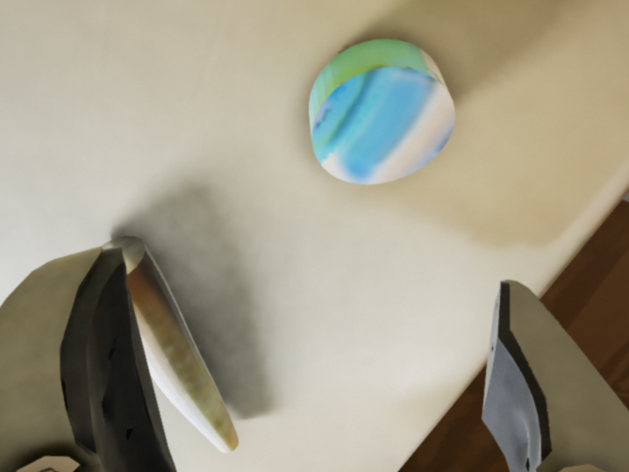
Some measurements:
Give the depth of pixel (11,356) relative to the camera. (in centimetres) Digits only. 8.3
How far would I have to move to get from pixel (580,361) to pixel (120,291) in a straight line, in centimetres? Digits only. 6.6
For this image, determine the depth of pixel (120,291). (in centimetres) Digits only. 9.6
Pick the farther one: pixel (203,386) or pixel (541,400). pixel (203,386)
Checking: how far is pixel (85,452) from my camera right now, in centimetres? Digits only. 8.2
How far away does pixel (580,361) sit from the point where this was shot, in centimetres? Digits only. 10.3
